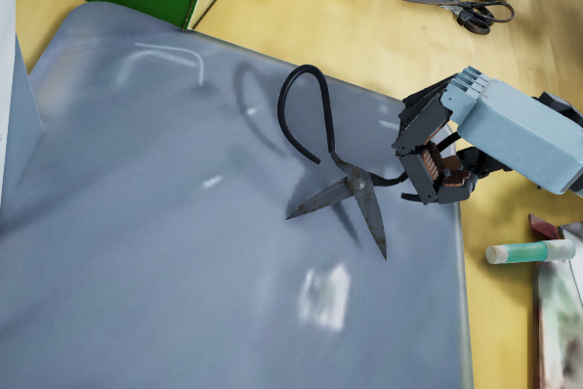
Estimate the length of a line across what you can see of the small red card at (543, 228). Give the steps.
Real span: about 3.8 cm
Opposite edges: (529, 221), (559, 237)
Span in the image = sqrt((559 - 529)^2 + (237 - 221)^2) = 34 px
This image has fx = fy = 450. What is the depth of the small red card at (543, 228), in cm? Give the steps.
Depth = focal length * real span / span in the image = 450 * 3.8 / 34 = 50.3 cm
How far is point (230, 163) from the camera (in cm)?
42.5
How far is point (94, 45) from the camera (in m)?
0.433
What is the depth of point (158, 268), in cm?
36.2
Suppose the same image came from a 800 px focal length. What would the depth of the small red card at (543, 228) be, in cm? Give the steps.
Depth = focal length * real span / span in the image = 800 * 3.8 / 34 = 89.4 cm
